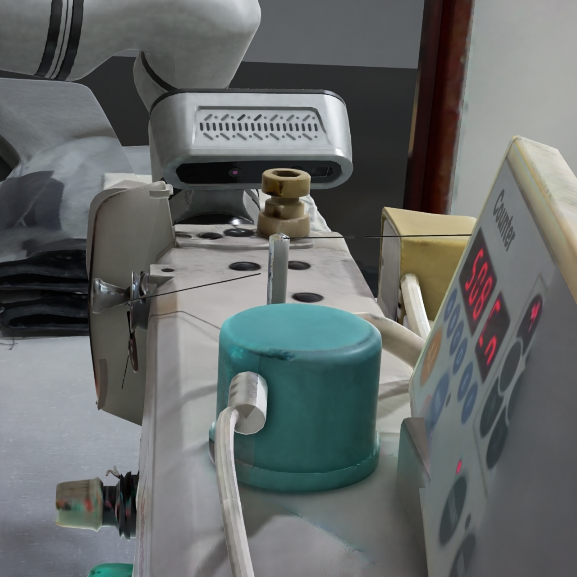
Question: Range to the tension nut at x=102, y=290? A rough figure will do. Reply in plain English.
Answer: From the viewpoint of this photo, the tension nut at x=102, y=290 is 47 cm away.

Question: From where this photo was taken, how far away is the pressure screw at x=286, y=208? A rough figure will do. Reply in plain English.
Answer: In camera coordinates, the pressure screw at x=286, y=208 has a depth of 51 cm.

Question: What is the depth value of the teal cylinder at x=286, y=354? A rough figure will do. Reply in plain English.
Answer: The teal cylinder at x=286, y=354 lies at roughly 31 cm from the camera.

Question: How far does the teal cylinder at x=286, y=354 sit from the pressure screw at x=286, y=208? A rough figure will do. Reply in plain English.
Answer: distance from the pressure screw at x=286, y=208 to the teal cylinder at x=286, y=354 is roughly 20 cm

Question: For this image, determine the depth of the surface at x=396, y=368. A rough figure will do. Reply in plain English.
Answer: The camera is separated from the surface at x=396, y=368 by 40 cm.

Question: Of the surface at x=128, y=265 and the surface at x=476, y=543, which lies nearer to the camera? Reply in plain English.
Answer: Looking at the surface at x=128, y=265 and the surface at x=476, y=543, what sits nearer the lens is the surface at x=476, y=543.

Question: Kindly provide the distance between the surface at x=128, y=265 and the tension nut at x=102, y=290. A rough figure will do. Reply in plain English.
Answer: The actual distance between the surface at x=128, y=265 and the tension nut at x=102, y=290 is close to 4 cm.

